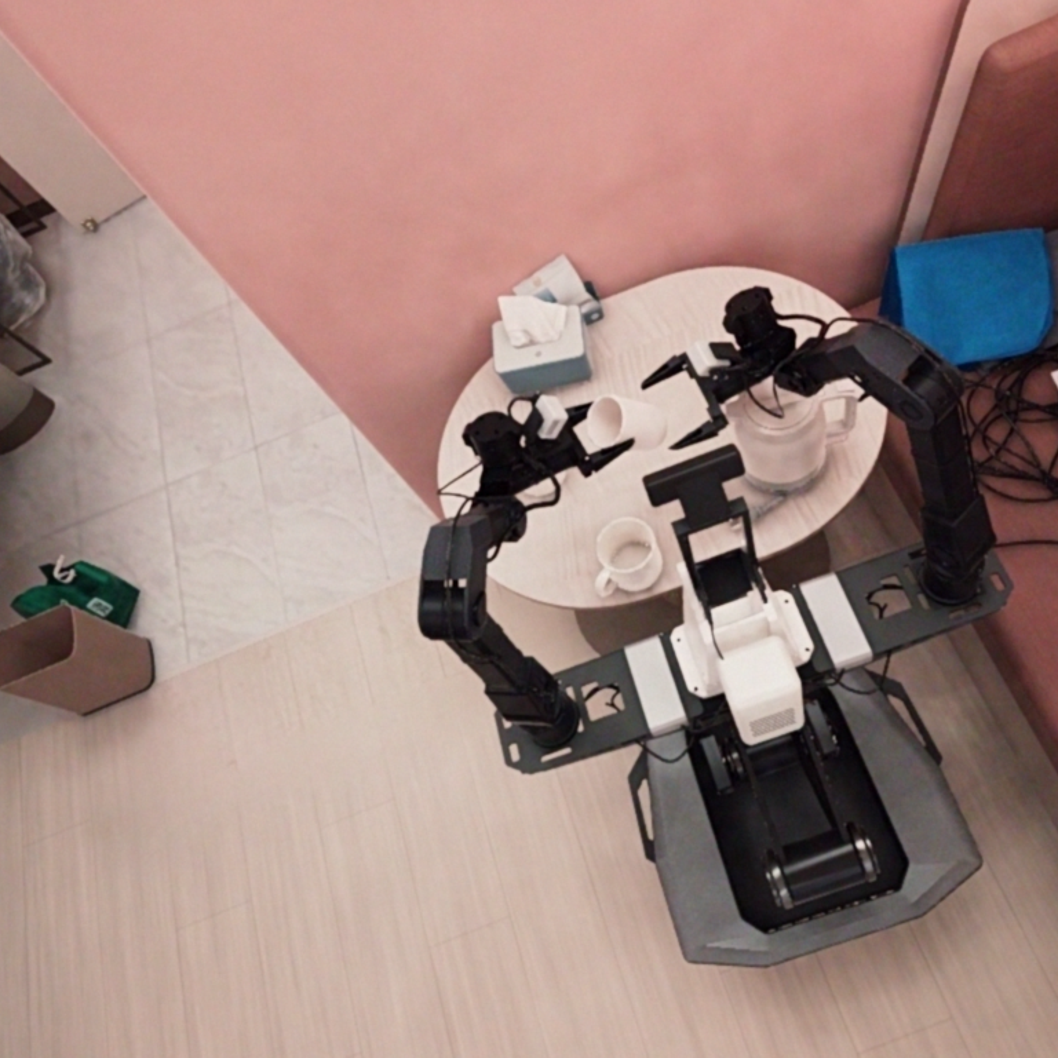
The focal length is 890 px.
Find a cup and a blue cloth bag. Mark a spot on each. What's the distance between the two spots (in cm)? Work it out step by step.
Cup: pixel (612, 427), depth ≈ 129.3 cm
Blue cloth bag: pixel (969, 306), depth ≈ 175.1 cm
Offset in the image plane ≈ 77.0 cm
Depth offset = 175.1 - 129.3 = 45.8 cm
Distance = sqrt(offset in the image plane^2 + depth offset^2) = sqrt(77.0^2 + 45.8^2) = 89.6 cm
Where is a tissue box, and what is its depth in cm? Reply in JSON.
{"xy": [568, 368], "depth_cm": 156.6}
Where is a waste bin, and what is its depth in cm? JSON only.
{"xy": [92, 648], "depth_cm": 224.1}
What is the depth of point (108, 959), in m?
2.158
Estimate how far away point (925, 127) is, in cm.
159.4
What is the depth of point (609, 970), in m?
1.915
